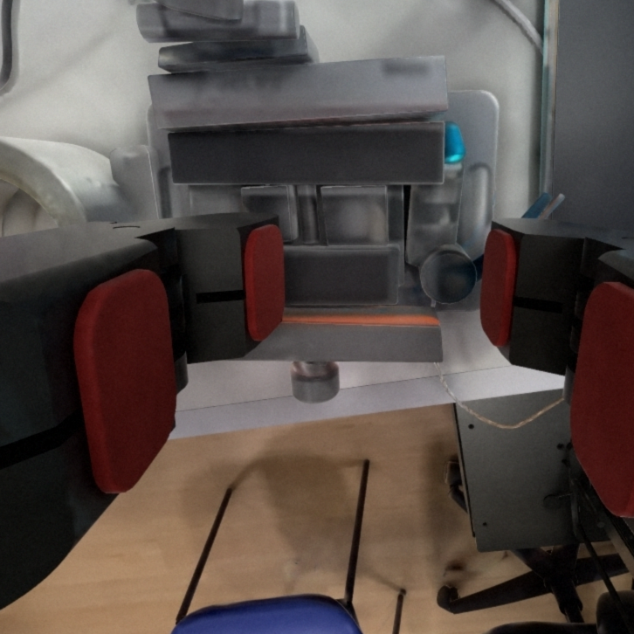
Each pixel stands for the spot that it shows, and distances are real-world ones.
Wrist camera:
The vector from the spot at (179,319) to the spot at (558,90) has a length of 179 millimetres.
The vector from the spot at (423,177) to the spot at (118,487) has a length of 131 millimetres.
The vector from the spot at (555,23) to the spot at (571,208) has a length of 77 millimetres.
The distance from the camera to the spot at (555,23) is 177 millimetres.
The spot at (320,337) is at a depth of 174 millimetres.
